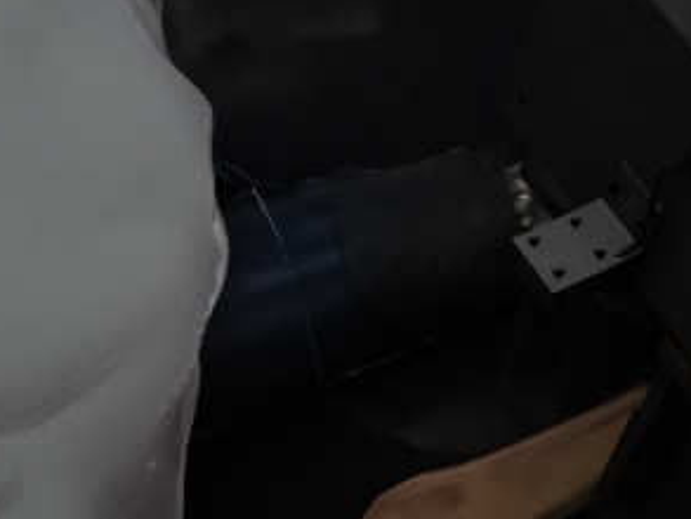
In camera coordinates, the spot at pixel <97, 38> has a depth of 46.9 inches.
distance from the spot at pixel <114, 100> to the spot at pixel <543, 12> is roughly 6.3 inches
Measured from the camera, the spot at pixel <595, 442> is 46.8 inches away.
